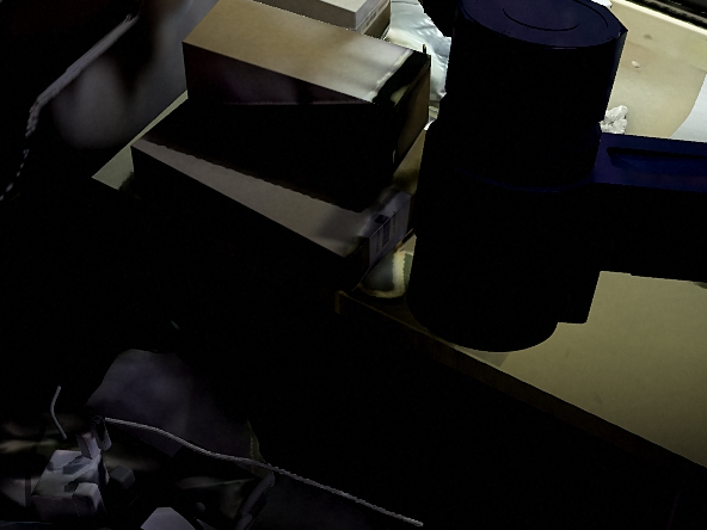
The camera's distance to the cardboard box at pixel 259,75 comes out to 4.2 ft.
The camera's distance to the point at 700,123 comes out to 4.6 ft.
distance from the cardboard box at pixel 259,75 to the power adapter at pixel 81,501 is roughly 1.3 ft
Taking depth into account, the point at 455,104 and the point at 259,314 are 2.3 ft apart.
